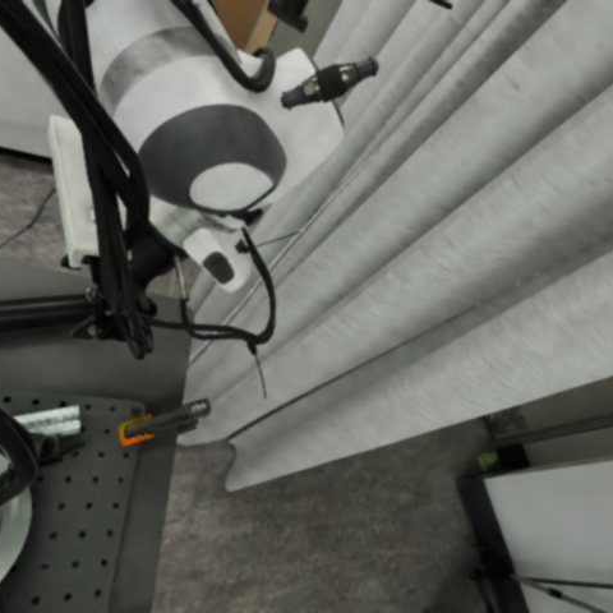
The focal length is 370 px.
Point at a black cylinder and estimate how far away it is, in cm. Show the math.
Location: (44, 312)
Opposite edges: (17, 297), (21, 330)
Size in pixels = √((21 − 17)² + (330 − 297)²) = 33 px
Physical size ≈ 3.8 cm
Distance = focal length × physical size ÷ size in pixels = 370 × 3.8 ÷ 33 = 42.6 cm
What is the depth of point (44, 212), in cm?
138.7
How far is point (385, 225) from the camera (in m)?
0.465
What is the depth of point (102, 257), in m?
0.132
